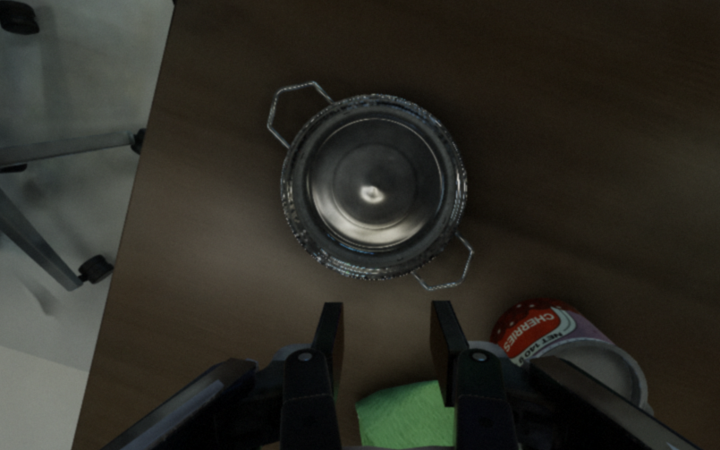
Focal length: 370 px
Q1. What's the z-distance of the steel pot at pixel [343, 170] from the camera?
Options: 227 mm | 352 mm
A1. 227 mm

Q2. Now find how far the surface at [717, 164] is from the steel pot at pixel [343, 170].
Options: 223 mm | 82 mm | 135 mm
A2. 223 mm

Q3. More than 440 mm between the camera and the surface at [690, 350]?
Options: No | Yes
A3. No

